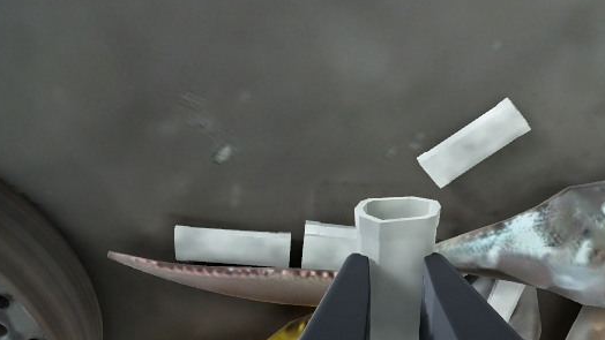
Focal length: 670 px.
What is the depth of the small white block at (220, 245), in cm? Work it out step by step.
True size ≈ 3.2 cm
Edges: (174, 243), (289, 250)
Size in the image = √((289 - 174)² + (250 - 243)²) = 115 px
Depth = focal length × true size / size in the image = 670 × 3.2 / 115 = 18.6 cm
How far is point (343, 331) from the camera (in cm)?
7.5
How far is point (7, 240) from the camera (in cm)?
16.9
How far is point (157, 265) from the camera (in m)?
0.18
